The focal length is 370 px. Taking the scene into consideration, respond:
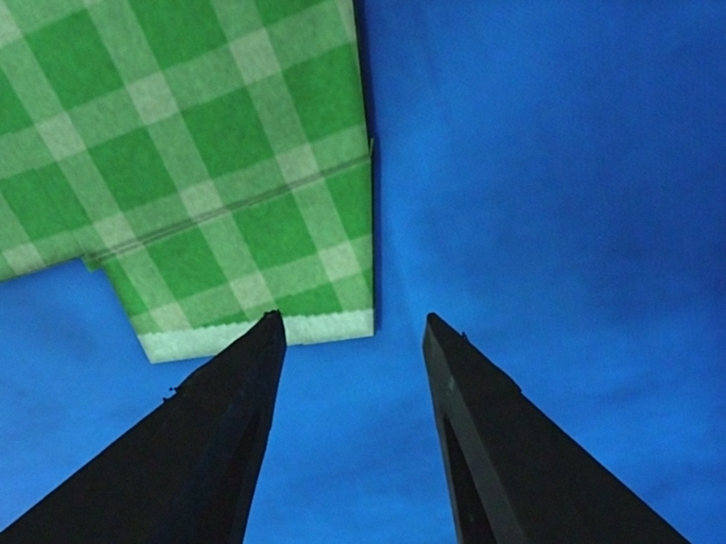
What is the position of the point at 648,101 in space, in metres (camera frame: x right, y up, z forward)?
(0.104, 0.062, 0.136)

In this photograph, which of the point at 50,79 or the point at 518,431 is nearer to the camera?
the point at 518,431

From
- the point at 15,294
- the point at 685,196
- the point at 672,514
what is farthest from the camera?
the point at 672,514

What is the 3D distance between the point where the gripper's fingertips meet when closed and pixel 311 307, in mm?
64

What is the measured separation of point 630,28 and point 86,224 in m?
0.217

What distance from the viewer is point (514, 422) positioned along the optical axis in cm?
6.2

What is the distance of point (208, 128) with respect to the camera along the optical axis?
13.9 centimetres

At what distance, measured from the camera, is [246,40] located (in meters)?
0.129

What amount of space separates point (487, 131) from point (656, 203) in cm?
7.5

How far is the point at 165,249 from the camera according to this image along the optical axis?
0.155 metres

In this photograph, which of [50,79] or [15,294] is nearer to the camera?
[50,79]

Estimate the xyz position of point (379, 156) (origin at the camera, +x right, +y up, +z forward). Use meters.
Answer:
(0.006, 0.045, 0.145)

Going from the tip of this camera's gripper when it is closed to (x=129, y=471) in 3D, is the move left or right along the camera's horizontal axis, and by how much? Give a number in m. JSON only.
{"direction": "left", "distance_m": 0.031}

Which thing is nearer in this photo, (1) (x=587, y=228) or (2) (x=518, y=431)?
(2) (x=518, y=431)

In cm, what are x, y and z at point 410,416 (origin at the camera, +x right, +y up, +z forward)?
(2.4, -7.2, 18.6)

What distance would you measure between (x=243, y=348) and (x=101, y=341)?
136 mm

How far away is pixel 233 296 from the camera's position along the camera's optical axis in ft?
0.530

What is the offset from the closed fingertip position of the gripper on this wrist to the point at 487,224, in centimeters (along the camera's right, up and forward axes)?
(5.4, 3.2, 5.2)

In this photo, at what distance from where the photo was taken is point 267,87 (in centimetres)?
13.4

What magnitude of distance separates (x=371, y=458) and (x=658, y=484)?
14.7 centimetres

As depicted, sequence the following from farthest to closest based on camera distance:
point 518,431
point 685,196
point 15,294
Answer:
point 15,294 > point 685,196 > point 518,431

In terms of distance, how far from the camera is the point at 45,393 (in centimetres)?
18.8

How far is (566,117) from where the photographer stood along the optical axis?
0.139 meters

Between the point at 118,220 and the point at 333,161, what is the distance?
91mm

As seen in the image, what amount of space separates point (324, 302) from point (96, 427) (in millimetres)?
143

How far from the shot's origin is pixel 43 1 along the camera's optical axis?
126 millimetres

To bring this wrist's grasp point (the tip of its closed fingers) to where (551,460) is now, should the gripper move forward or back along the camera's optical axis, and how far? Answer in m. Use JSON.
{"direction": "back", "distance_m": 0.046}
